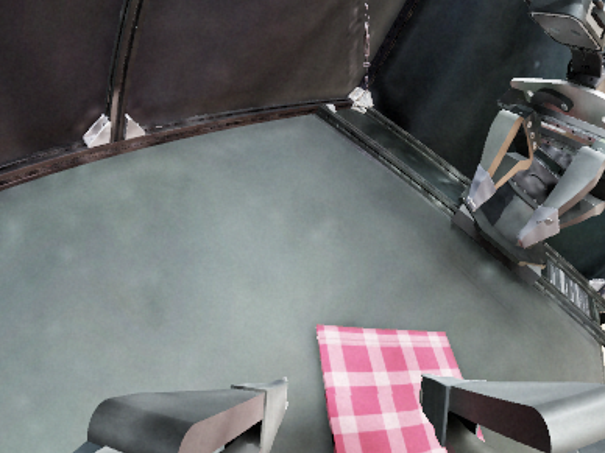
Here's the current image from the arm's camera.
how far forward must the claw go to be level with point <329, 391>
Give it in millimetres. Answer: 132 millimetres.
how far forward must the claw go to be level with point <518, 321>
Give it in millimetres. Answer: 336 millimetres.
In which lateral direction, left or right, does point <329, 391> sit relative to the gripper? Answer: Left.
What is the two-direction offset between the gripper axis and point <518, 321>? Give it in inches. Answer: 9.8 inches to the right; 4.4 inches down.
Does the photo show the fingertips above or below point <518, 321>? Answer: Below.
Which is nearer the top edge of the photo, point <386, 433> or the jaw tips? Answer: The jaw tips.
